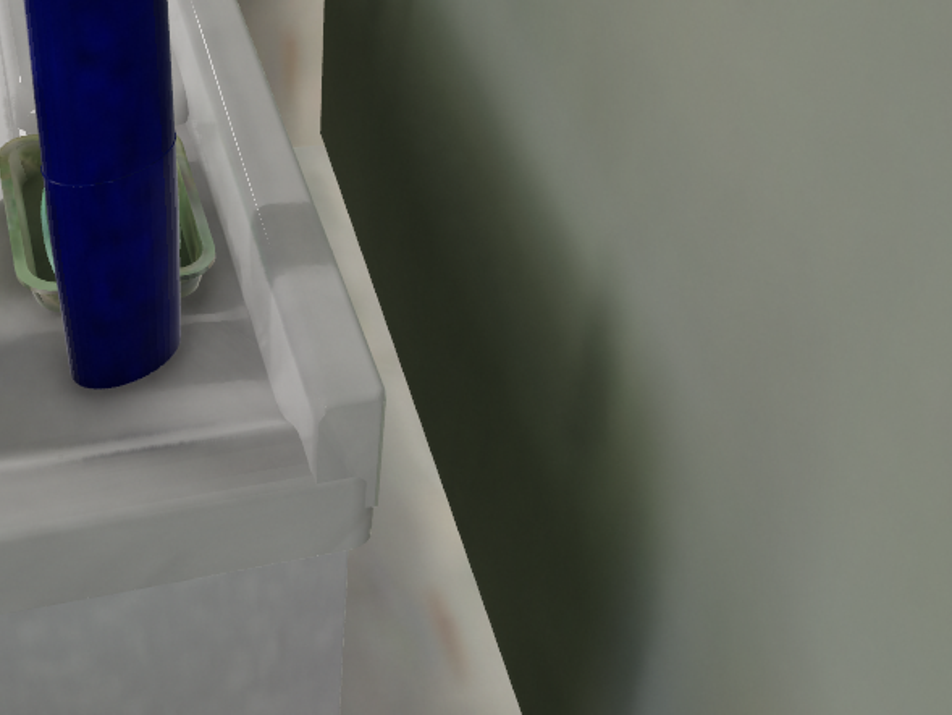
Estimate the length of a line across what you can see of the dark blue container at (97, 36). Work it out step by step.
Actual span ≈ 5.1 cm
Edges: (40, 166), (176, 152)
Span in the image = √((176 - 40)² + (166 - 152)²) = 137 px
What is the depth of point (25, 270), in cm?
61.8
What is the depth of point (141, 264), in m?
0.570
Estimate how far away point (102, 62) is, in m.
0.504
